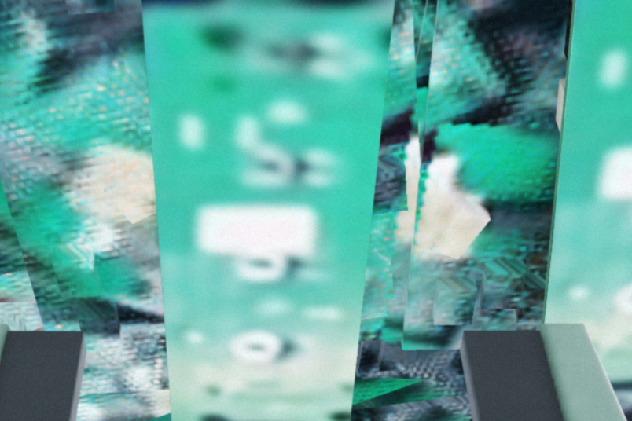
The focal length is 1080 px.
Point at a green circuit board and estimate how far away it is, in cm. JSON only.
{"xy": [278, 52], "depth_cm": 11.5}
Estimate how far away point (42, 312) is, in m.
0.15
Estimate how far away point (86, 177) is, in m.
0.14
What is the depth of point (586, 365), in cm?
10.2
